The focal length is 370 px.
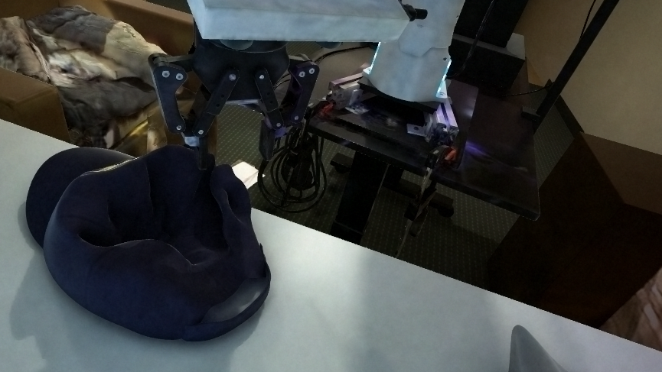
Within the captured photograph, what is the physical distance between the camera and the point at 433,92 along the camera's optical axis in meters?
0.760

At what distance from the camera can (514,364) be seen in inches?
10.44

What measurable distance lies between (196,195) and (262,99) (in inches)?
5.61

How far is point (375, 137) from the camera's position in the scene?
729mm

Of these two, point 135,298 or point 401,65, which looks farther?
point 401,65

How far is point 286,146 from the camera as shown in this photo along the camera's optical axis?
844 mm

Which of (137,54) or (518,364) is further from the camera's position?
(137,54)

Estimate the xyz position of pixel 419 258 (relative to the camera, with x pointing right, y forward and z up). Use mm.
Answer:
(363, 1562, -300)

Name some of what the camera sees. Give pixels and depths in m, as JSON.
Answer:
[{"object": "navy blue cap", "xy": [156, 278], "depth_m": 0.291}]

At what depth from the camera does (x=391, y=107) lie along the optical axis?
32.60 inches

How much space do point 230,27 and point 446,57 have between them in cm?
62.7

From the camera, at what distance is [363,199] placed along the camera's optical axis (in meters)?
0.863

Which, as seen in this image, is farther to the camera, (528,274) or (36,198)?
(528,274)

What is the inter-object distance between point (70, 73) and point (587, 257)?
1.542 metres

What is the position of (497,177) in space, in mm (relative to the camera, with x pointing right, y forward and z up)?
(307, 709, 16)

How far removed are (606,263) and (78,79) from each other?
1.539 metres

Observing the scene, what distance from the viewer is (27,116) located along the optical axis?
2.277 feet

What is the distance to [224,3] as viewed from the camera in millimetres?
180
